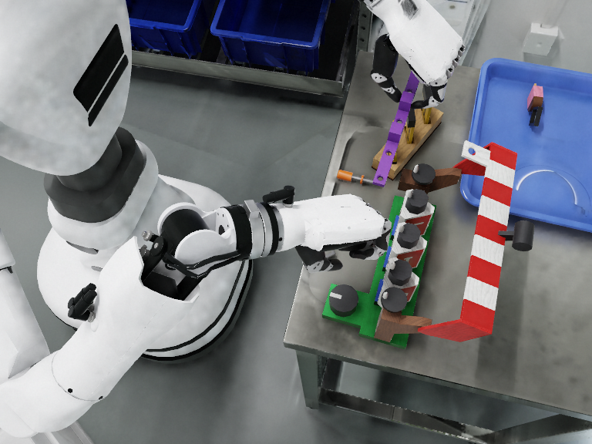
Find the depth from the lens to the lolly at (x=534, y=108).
35 inches.
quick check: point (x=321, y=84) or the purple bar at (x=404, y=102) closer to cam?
The purple bar at (x=404, y=102).
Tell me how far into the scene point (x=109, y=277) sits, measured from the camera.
19 inches.
